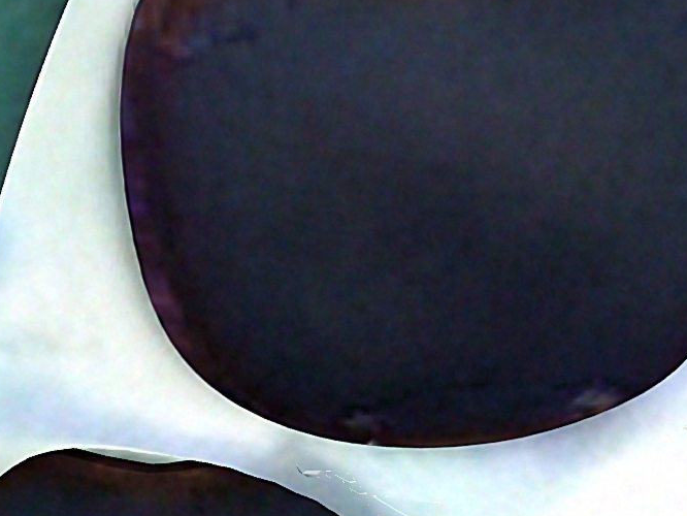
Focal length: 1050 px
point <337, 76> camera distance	4.6 in
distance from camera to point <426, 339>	5.3 in
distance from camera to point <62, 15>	4.7 in
